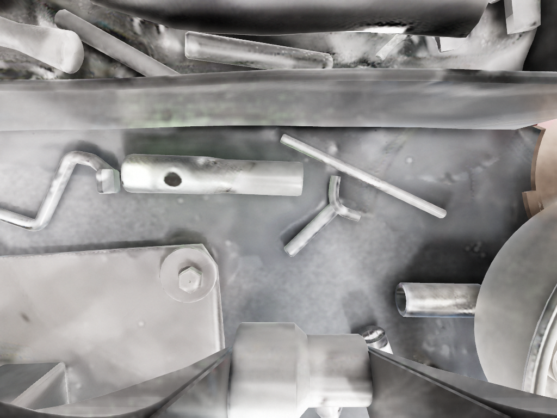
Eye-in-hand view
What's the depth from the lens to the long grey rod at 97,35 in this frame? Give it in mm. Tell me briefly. Close to 130 mm.
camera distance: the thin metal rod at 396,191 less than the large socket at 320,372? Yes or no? no
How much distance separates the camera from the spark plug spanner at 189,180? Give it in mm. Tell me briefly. Close to 170 mm.
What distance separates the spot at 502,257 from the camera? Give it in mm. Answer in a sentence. The depth is 150 mm.
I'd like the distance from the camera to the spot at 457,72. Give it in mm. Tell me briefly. Roughly 89 mm.
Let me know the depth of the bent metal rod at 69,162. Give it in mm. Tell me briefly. Roughly 184 mm.
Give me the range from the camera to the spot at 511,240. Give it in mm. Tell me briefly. Depth: 154 mm.
